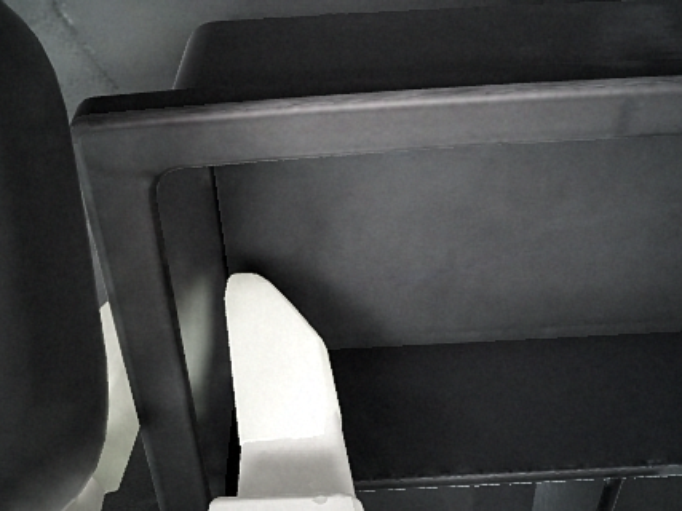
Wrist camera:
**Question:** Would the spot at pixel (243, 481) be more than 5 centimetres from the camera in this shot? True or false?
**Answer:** true

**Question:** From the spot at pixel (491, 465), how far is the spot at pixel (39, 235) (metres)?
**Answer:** 0.134

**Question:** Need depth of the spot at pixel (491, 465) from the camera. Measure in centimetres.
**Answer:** 17.5

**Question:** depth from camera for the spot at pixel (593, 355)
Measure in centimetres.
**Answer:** 19.6

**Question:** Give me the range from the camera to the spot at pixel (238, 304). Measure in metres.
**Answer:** 0.154

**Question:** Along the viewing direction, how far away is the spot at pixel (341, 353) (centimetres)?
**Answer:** 20.1

